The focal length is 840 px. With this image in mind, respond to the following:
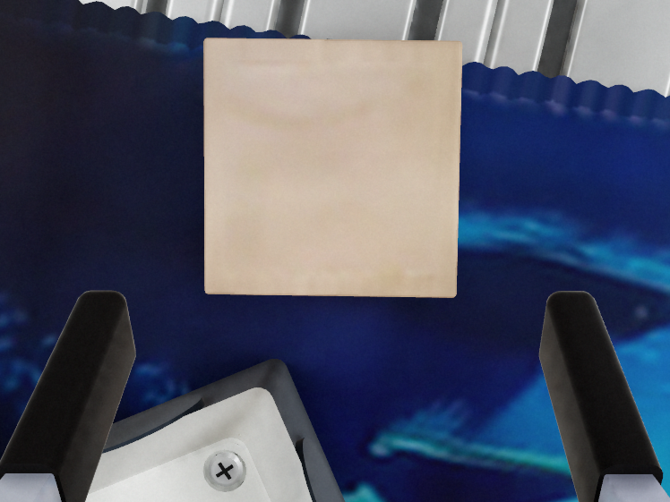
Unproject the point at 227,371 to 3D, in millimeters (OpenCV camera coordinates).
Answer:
(-33, 37, 256)

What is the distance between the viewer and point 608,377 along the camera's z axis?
0.144 meters

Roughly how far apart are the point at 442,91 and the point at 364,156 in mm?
23

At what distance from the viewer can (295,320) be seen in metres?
0.254

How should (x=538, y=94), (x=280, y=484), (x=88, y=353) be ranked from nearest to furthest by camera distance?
(x=88, y=353) → (x=280, y=484) → (x=538, y=94)

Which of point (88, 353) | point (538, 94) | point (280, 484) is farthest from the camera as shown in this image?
point (538, 94)

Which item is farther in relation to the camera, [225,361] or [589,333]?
[225,361]

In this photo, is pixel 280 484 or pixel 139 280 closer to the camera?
pixel 280 484

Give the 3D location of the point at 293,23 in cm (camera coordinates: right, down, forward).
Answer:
(-1.3, -6.9, 25.7)

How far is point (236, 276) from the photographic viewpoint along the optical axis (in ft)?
0.638

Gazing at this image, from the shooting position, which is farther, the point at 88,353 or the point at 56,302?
the point at 56,302

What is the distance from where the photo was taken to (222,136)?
192 mm

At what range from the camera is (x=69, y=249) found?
255 mm

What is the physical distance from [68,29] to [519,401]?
0.174m

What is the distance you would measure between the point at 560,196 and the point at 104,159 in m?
0.136

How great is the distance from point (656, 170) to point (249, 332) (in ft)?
0.429

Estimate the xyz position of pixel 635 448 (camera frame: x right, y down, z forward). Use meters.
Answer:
(0.047, 0.031, 0.130)

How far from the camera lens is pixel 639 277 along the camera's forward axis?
249mm

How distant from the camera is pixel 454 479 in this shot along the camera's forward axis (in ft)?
0.840

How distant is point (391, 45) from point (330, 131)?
2.4 centimetres

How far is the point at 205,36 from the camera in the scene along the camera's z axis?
24.8cm

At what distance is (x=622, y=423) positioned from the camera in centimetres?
13.5

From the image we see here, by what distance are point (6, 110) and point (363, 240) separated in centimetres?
12.6
